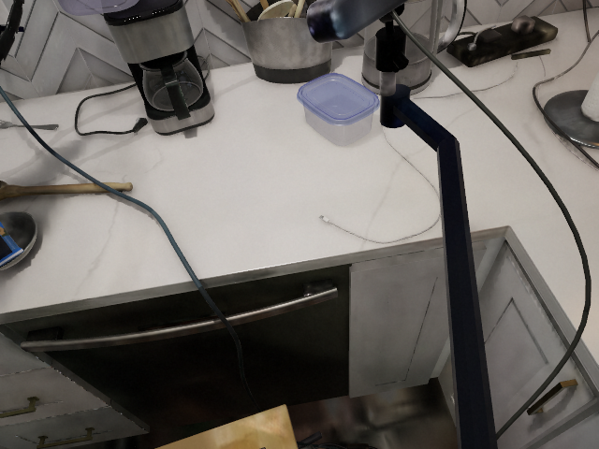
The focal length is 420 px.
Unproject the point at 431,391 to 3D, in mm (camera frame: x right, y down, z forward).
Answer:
(443, 559, 1395)

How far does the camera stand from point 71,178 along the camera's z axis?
0.850 m

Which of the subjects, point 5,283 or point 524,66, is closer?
point 5,283

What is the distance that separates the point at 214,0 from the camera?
0.947 meters

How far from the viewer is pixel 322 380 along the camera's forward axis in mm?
1157

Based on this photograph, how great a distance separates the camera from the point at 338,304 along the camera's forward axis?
836mm

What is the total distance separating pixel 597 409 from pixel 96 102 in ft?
3.840

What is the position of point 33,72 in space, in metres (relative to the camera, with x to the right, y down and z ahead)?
(-0.645, -0.369, 1.010)

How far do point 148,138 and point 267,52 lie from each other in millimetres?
327

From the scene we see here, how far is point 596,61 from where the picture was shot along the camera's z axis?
3.092ft

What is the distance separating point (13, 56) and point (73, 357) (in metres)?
0.707

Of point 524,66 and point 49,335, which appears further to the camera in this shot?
point 524,66

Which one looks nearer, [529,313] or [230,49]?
[529,313]

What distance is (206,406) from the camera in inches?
46.44

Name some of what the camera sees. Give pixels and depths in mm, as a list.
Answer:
- blue lid [348, 95]: 829 mm
- glass carafe [184, 80]: 852 mm
- dark rectangular tray [490, 41]: 969 mm

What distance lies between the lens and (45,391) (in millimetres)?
937

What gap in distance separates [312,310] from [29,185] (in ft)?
2.057

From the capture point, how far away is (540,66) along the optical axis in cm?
94.8
